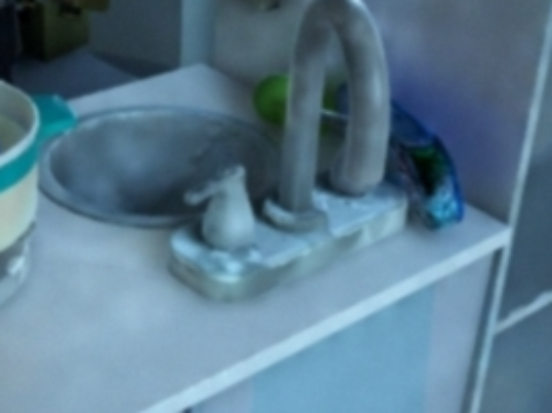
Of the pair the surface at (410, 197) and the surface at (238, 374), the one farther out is the surface at (410, 197).
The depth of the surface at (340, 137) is 78.0 cm.
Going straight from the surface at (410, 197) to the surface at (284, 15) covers 18.3 cm.
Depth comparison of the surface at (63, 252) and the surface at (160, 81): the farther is the surface at (160, 81).
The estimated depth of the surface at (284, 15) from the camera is 78.8 cm.
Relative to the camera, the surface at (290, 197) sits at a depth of 63.4 cm.
